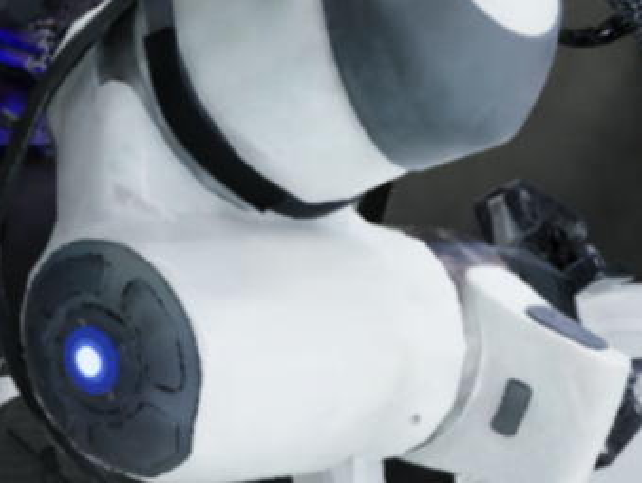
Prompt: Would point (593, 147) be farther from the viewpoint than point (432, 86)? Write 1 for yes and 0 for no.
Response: 1

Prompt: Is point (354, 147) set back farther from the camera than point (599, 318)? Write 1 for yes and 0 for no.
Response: 0

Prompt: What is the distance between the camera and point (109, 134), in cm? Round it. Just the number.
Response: 40

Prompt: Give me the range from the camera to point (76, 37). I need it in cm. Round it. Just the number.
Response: 42

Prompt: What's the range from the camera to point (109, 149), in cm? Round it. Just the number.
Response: 40

